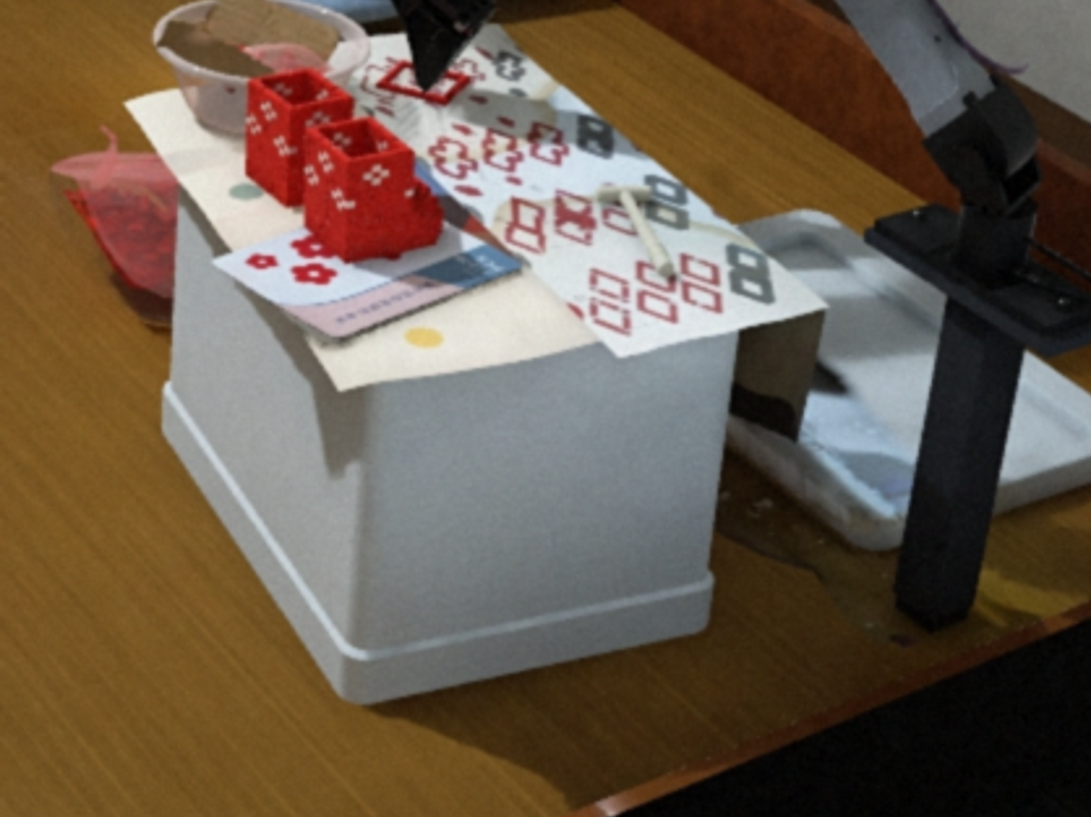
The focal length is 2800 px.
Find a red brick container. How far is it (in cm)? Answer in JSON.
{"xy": [369, 204], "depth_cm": 226.0}
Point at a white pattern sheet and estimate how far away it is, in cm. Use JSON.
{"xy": [505, 139], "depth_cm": 251.6}
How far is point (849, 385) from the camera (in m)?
2.832
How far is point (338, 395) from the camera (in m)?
2.245
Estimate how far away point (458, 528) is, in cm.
228.1
